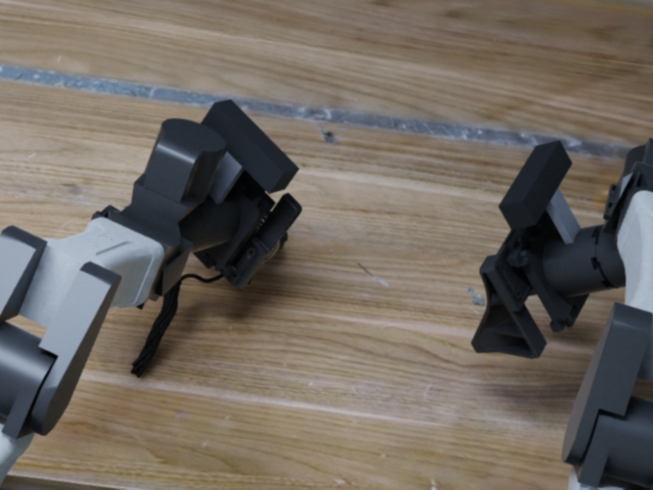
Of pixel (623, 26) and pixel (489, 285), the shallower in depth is pixel (489, 285).
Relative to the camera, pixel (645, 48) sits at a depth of 2.3 m.
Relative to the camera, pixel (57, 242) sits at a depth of 1.5 m.
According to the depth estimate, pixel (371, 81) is 2.1 m from the camera.
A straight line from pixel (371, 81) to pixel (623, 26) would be 0.3 m long.
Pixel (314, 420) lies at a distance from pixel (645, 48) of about 0.7 m.
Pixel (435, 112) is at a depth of 2.1 m.
